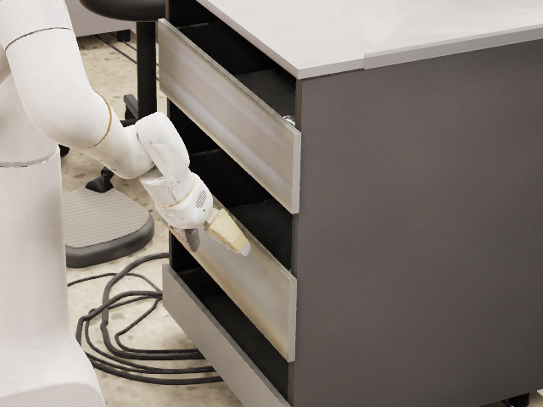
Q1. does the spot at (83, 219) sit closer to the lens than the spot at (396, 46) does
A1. No

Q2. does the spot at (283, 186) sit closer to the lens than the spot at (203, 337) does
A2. Yes

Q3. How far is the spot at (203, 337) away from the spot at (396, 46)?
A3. Roughly 0.82 meters.

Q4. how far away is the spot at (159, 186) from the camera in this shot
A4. About 2.59 meters.

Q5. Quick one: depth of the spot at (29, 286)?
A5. Roughly 2.75 meters from the viewpoint.

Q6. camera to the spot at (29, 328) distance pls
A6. About 2.78 meters.

